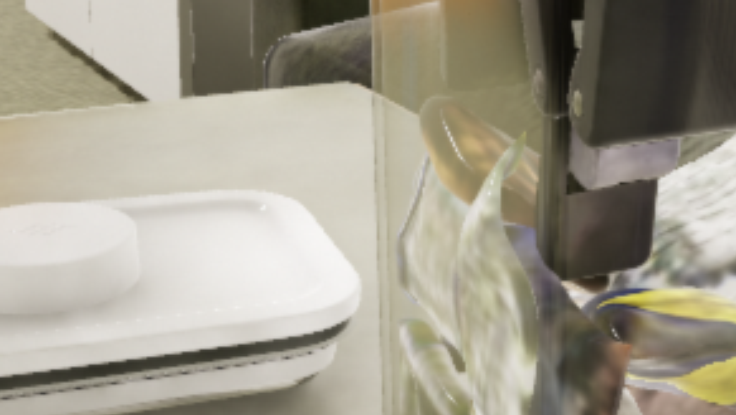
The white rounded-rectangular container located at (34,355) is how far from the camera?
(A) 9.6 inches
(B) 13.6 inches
B
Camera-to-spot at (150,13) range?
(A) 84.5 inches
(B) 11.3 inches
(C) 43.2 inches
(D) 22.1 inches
A
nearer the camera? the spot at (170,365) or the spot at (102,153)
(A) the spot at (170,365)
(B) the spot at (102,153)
A
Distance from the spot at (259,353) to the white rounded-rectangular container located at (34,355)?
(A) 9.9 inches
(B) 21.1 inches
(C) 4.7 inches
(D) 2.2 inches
D
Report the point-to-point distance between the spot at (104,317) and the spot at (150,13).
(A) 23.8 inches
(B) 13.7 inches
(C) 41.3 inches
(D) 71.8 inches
D
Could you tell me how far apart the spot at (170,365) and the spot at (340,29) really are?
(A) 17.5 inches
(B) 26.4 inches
B
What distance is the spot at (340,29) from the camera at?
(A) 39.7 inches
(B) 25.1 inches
A
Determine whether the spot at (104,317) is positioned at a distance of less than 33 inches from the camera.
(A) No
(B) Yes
B
